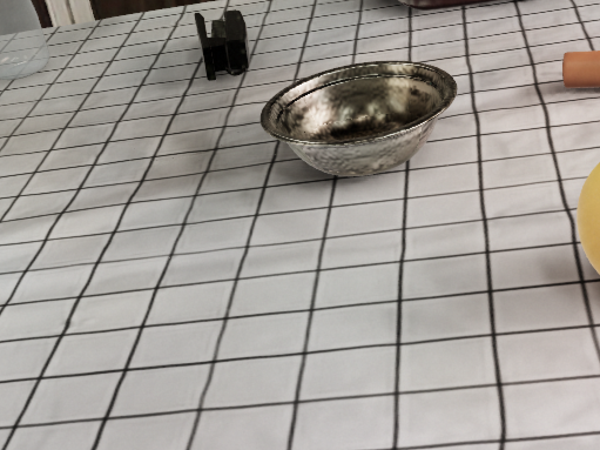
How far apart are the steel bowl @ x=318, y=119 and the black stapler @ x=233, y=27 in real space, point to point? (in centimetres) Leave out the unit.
21.9
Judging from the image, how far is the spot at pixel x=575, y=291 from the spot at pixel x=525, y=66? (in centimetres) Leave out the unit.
31.0
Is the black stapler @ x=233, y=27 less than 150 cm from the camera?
Yes
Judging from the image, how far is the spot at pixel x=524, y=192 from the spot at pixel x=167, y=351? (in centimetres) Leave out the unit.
23.7
